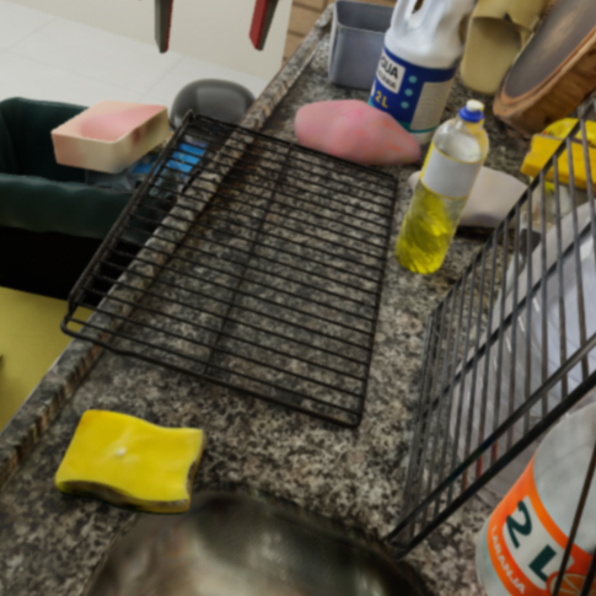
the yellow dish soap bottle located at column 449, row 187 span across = 5.8 cm
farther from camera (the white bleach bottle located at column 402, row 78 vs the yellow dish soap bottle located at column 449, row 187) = the white bleach bottle
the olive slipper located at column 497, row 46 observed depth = 119.7 cm
